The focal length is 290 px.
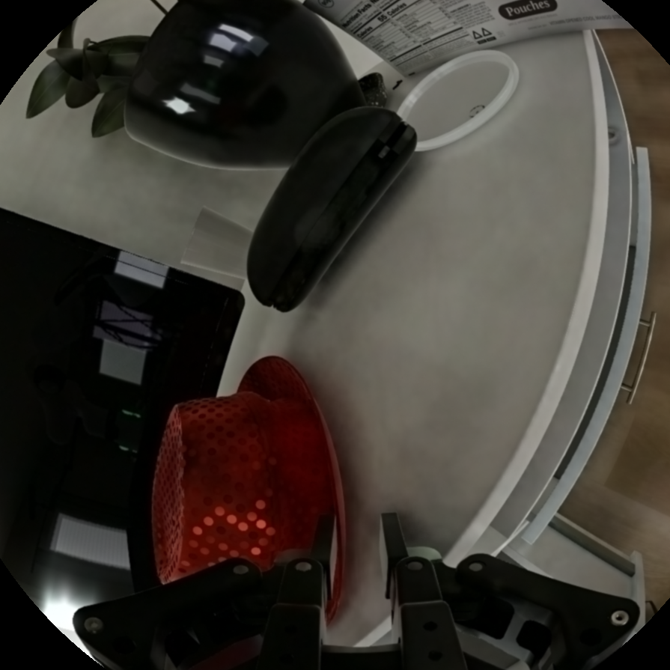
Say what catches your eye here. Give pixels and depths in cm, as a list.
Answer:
- white round dish (488, 87): 12.1 cm
- black elongated case (355, 171): 14.9 cm
- potted plant (192, 103): 16.2 cm

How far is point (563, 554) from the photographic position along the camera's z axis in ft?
0.71

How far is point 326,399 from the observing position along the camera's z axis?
0.600ft

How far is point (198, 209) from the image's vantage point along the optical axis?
1.413 ft

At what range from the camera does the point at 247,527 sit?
0.373 ft

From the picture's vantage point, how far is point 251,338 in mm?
340

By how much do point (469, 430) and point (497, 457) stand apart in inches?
0.65

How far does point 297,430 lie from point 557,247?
0.17 m

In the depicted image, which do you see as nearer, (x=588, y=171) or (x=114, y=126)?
(x=588, y=171)

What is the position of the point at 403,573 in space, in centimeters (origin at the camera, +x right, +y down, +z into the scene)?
(1.9, 6.9, 6.1)

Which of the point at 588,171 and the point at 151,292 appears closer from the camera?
the point at 588,171

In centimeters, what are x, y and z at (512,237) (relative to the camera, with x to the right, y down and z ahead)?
(7.6, -4.2, 10.2)

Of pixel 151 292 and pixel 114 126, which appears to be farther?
pixel 114 126

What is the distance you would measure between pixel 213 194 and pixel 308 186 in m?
0.38

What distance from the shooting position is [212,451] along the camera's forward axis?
0.13m

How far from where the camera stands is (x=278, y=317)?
0.935 ft

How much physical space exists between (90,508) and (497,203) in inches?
20.44

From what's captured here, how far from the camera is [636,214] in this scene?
24.7cm
